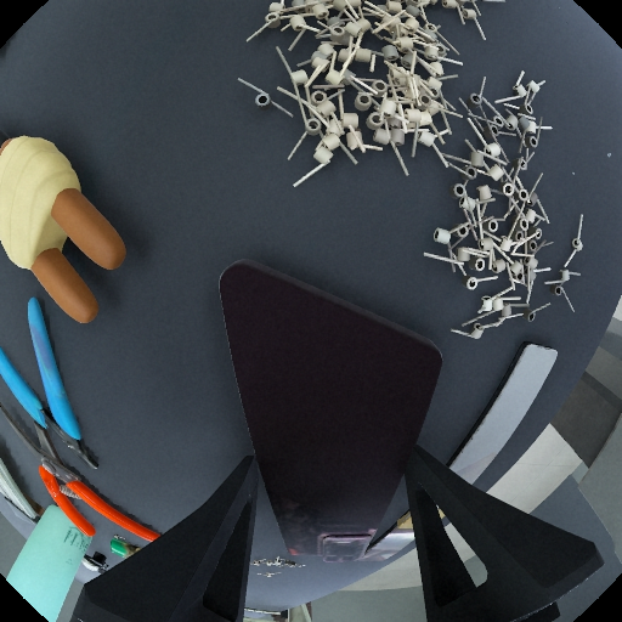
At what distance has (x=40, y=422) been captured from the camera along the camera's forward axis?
97mm

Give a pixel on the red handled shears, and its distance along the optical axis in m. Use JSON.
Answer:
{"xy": [47, 462], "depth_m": 0.111}

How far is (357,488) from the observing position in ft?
0.32

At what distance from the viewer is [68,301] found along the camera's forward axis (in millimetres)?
63

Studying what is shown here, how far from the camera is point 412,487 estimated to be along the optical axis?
8.3cm

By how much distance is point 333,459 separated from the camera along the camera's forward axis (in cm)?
8.9

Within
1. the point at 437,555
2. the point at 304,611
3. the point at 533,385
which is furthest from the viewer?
the point at 304,611

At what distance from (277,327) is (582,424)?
0.46 metres

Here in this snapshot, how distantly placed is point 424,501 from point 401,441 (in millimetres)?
25

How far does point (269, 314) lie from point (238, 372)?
2.0 centimetres

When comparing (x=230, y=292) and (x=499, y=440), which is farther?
(x=499, y=440)

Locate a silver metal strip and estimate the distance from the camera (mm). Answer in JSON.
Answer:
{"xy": [493, 439], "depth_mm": 101}

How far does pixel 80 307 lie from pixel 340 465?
102mm

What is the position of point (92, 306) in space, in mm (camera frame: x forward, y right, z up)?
(68, -68, 1)

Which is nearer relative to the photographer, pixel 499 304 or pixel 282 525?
pixel 499 304

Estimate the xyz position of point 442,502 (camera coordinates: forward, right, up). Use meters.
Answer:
(0.061, 0.038, -0.055)

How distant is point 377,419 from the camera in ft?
0.27

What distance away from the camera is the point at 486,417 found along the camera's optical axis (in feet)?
0.32

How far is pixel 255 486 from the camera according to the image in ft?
0.29

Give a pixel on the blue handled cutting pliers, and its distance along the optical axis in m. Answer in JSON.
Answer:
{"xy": [58, 408], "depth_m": 0.092}
